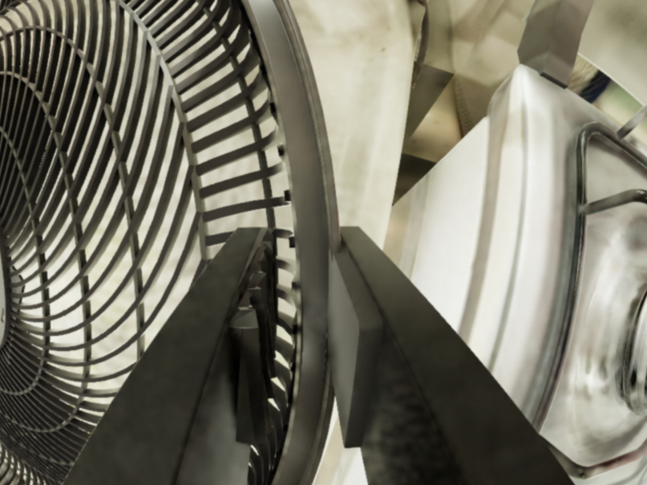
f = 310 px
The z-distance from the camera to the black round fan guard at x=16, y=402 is 120 mm.
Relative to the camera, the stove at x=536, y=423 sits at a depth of 90 mm.
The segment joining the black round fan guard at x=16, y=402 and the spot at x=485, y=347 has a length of 300 mm.
